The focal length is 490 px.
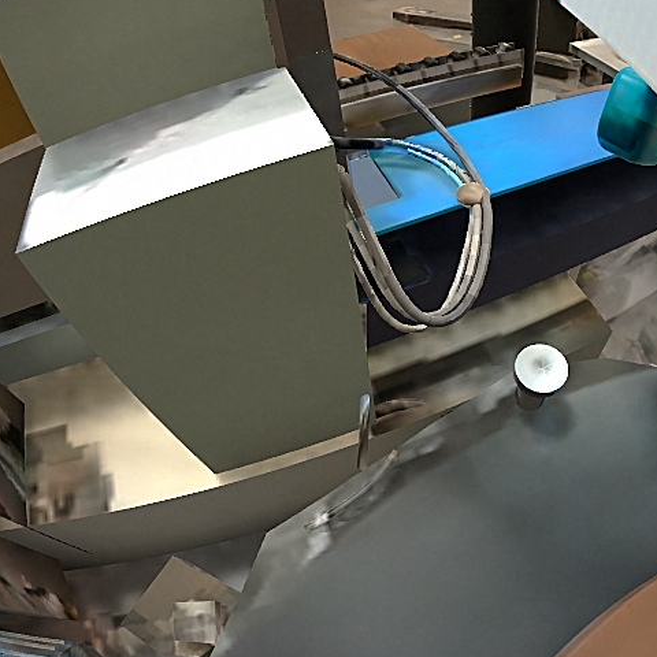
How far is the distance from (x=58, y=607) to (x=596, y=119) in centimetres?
76.5

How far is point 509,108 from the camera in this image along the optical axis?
1.02 metres

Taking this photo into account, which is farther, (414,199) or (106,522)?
(106,522)

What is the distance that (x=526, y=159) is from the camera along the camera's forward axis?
364 mm

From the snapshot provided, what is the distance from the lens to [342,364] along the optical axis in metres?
0.33

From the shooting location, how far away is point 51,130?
235mm

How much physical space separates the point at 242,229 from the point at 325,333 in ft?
0.34

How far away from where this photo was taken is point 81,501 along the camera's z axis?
41.6 cm

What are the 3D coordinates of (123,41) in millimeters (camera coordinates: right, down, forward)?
(-111, -149, 210)

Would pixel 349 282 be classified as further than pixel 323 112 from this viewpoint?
No

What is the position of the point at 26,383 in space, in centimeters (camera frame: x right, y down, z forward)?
(-35.8, 7.8, 50.5)

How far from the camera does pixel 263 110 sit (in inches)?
8.73

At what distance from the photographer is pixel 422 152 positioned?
1.246 ft

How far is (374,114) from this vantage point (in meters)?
0.70

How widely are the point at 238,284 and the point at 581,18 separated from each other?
0.22 metres

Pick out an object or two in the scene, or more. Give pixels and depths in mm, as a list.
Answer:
- machine housing (200, 318): 255 mm
- grey roller rail (494, 73): 699 mm
- cable (370, 233): 272 mm

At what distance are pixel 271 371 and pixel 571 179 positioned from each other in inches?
14.40

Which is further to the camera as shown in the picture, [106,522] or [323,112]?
[106,522]
